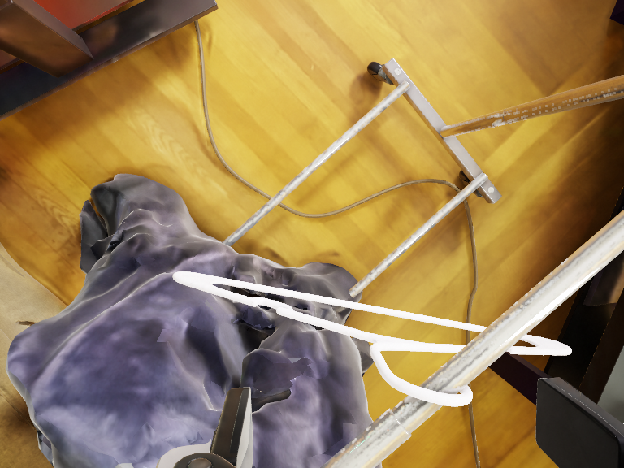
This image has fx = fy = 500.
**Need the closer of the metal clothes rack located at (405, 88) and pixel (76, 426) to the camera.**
I'd say pixel (76, 426).

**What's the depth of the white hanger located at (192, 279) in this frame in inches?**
The depth is 19.6 inches.

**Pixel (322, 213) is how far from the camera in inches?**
The depth is 45.3 inches.

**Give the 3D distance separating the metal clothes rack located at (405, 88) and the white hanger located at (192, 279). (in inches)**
Somewhere around 27.6 inches.

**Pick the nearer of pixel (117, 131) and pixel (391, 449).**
It looks like pixel (391, 449) is nearer.

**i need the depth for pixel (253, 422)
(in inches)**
The camera is 19.4 inches from pixel (253, 422).

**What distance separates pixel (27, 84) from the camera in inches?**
I'd estimate 39.6 inches.

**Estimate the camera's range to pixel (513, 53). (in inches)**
Roughly 45.3 inches.

